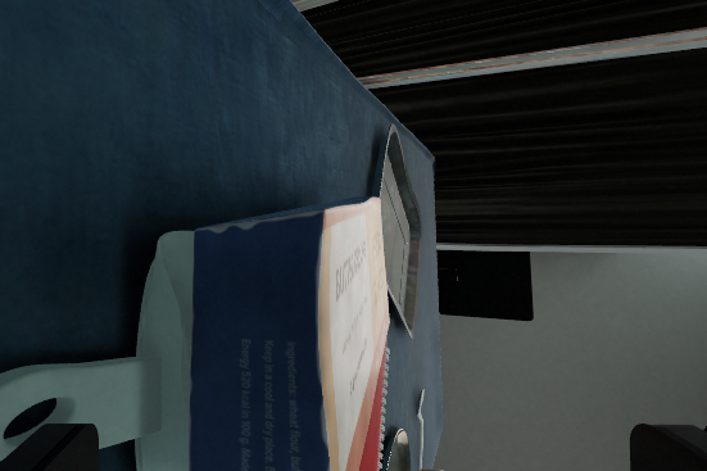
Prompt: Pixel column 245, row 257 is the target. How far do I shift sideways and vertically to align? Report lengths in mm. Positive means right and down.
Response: [-25, -30]

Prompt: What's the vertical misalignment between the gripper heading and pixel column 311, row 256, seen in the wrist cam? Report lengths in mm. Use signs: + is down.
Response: -31

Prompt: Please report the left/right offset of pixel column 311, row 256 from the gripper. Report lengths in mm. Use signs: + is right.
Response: -7

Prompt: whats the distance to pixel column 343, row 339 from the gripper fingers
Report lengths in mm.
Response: 55

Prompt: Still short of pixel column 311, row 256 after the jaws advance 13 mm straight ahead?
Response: Yes

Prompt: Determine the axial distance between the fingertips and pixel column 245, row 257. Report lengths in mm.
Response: 42

